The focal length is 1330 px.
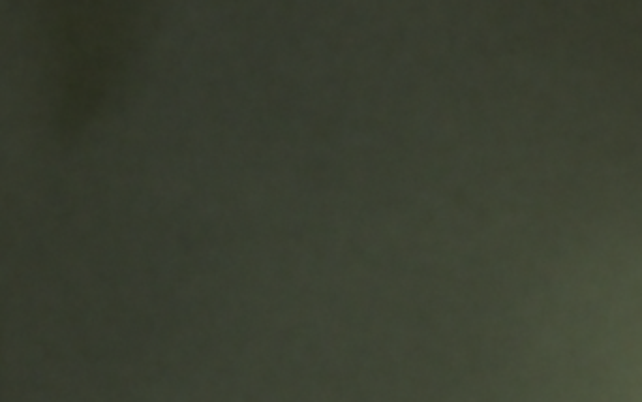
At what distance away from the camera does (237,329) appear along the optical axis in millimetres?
144

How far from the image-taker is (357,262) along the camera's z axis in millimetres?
151

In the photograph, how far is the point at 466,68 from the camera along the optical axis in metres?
0.155

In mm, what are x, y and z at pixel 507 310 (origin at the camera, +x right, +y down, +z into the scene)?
(24, 14, 168)

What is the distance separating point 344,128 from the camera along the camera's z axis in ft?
0.479

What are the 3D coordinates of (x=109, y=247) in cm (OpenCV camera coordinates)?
(-2.1, 0.5, 13.2)

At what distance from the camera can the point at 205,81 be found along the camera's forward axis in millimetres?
134

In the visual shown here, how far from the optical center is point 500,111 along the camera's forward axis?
15.9 cm

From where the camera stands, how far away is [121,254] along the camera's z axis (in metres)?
0.133

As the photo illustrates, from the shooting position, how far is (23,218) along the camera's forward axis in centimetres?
12.6

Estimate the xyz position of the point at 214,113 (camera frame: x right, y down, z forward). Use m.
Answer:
(-0.011, -0.009, 0.136)

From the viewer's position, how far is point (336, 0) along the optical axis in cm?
14.2
